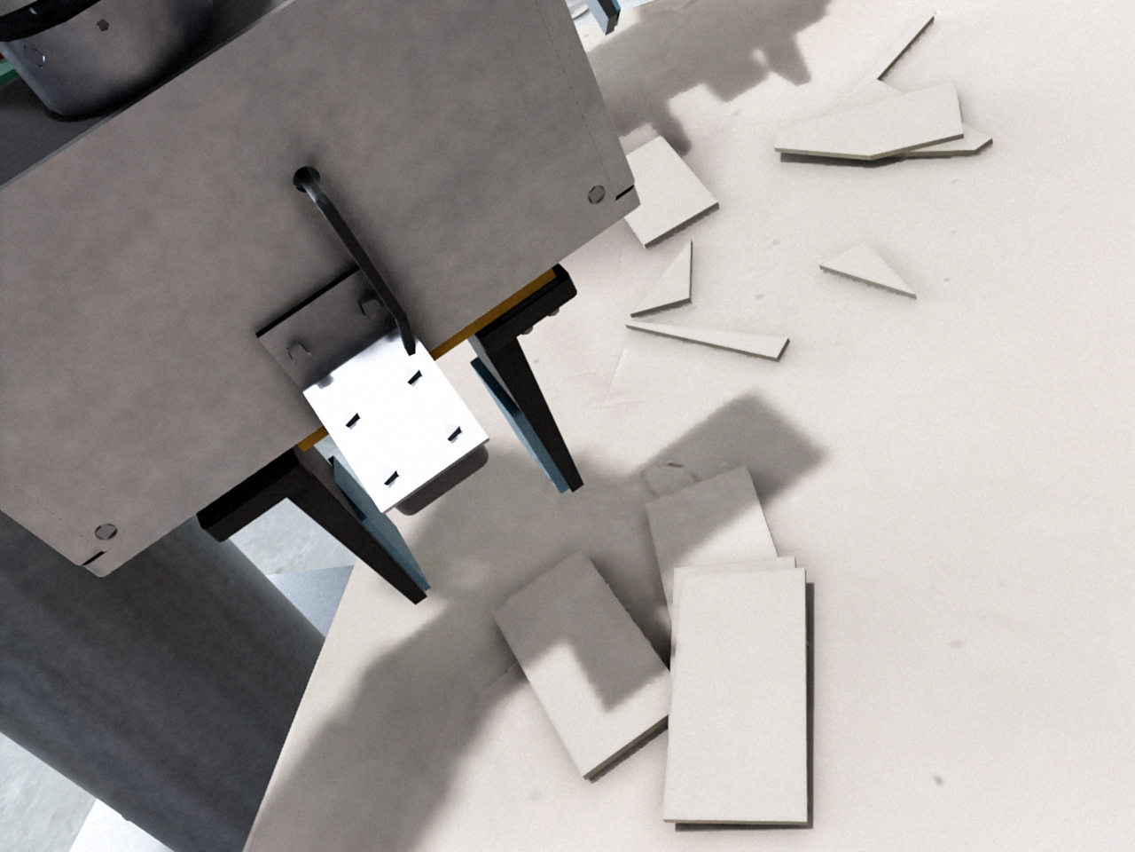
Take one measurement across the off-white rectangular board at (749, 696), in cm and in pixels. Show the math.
True span ≈ 3.6 cm
Endpoints: (672, 696), (806, 696)
Span in pixels = 806 - 672 = 134 px
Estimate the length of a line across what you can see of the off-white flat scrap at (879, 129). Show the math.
True span ≈ 6.4 cm
Endpoints: (796, 153), (959, 108)
Span in pixels = sqrt((959 - 796)^2 + (153 - 108)^2) = 169 px
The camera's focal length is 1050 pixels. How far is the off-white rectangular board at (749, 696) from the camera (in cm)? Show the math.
Distance = focal length * true span / span in pixels = 1050 * 3.6 / 134 = 28.2 cm
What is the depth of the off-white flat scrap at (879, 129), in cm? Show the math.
Distance = focal length * true span / span in pixels = 1050 * 6.4 / 169 = 39.8 cm
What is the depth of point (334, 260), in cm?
21.7
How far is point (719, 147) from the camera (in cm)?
47.6
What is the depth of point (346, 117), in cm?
20.0
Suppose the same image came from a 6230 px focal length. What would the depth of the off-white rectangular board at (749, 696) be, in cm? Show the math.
Distance = focal length * true span / span in pixels = 6230 * 3.6 / 134 = 167.4 cm
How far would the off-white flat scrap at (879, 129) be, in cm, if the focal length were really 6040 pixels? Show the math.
Distance = focal length * true span / span in pixels = 6040 * 6.4 / 169 = 228.7 cm
